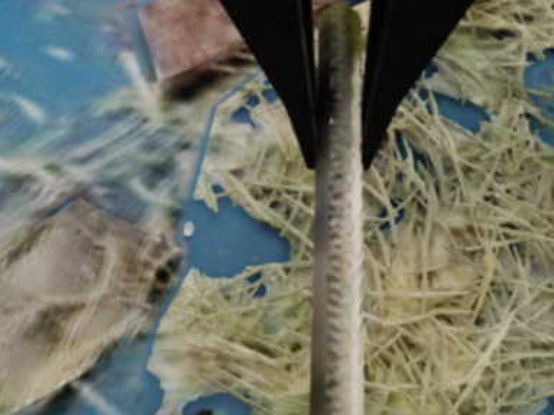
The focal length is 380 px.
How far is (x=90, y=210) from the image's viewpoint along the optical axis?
0.846ft

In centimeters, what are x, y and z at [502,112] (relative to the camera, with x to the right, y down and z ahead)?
(15.3, -6.5, 24.4)

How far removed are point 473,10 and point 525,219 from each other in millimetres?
156

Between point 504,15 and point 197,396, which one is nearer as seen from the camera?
point 197,396

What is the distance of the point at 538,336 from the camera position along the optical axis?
0.654 ft

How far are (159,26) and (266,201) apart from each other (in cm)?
14.9

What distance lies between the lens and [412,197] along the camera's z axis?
0.234m

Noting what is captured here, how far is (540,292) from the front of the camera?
0.686 ft

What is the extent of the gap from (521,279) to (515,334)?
0.108 feet

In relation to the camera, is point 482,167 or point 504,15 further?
point 504,15

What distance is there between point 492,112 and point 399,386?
0.189 m

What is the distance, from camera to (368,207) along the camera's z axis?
0.235 meters

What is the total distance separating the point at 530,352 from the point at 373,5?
203 millimetres

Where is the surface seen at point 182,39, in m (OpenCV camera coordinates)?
(-0.064, -0.116, 0.279)

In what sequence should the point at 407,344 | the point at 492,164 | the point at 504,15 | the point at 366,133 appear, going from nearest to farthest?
the point at 366,133 → the point at 407,344 → the point at 492,164 → the point at 504,15

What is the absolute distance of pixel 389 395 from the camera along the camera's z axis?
0.671 ft

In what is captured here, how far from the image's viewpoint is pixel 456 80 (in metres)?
0.246

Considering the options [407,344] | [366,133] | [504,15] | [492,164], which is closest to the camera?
[366,133]

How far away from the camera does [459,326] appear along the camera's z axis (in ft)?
0.687

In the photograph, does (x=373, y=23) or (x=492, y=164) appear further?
(x=492, y=164)

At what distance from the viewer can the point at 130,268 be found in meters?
0.244

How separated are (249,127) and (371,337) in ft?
0.515

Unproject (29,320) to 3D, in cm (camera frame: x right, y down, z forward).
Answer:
(-14.7, 6.8, 24.2)
